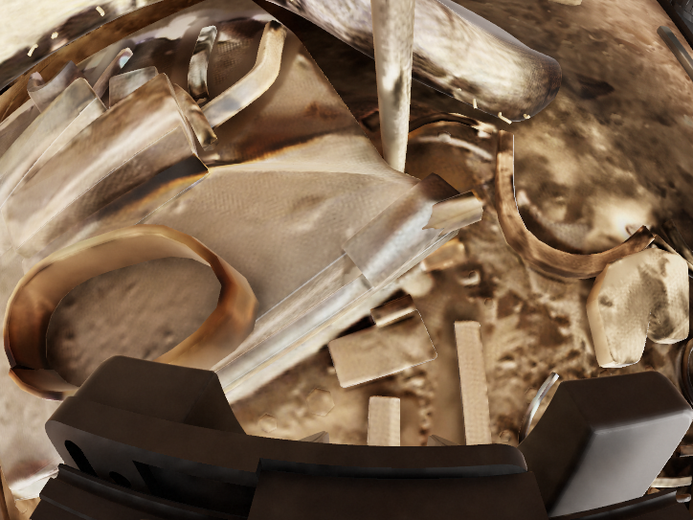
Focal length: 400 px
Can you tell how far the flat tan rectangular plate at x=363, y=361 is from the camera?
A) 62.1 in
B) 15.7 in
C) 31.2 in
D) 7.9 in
D) 7.9 in
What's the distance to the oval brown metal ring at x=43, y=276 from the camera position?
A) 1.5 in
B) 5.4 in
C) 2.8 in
B) 5.4 in
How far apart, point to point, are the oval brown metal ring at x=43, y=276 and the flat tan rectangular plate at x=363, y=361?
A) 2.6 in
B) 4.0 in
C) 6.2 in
C) 6.2 in
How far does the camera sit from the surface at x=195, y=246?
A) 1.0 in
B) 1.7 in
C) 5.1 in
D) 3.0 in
C) 5.1 in
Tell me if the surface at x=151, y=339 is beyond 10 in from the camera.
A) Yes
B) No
B) No
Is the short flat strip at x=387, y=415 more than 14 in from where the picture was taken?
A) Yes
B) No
B) No
